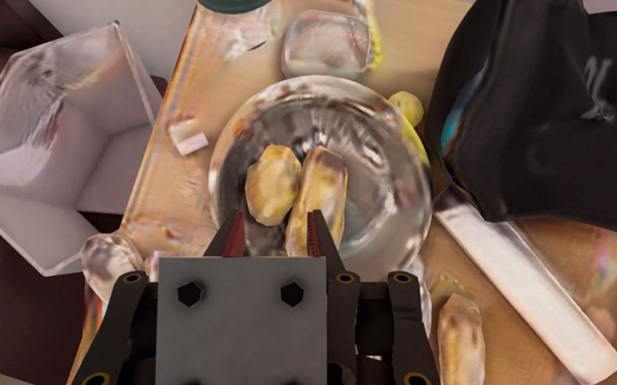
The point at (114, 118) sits 0.451 m from the camera.
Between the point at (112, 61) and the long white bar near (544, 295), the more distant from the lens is the point at (112, 61).
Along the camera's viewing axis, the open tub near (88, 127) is 0.435 m out.
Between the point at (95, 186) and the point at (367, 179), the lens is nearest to the point at (367, 179).
